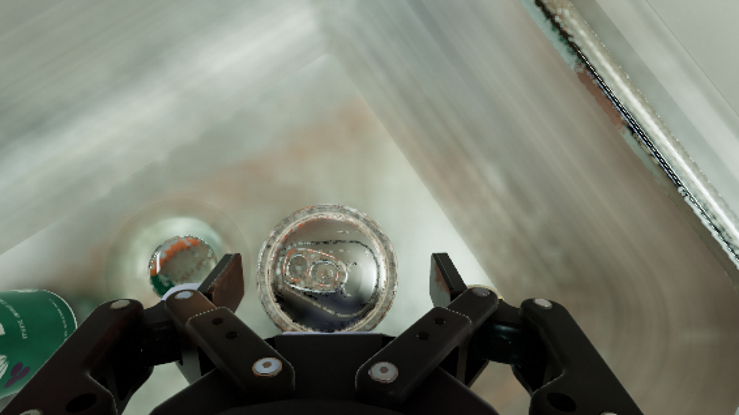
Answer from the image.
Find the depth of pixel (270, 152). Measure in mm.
It's about 259 millimetres away.
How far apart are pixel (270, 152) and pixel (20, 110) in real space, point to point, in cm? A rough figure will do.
I get 14 centimetres.
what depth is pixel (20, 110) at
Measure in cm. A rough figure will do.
Maybe 21 centimetres.
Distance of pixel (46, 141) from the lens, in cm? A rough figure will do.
23 centimetres, roughly.
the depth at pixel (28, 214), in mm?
Maybe 243 millimetres.
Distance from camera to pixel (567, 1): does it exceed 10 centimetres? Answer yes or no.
yes
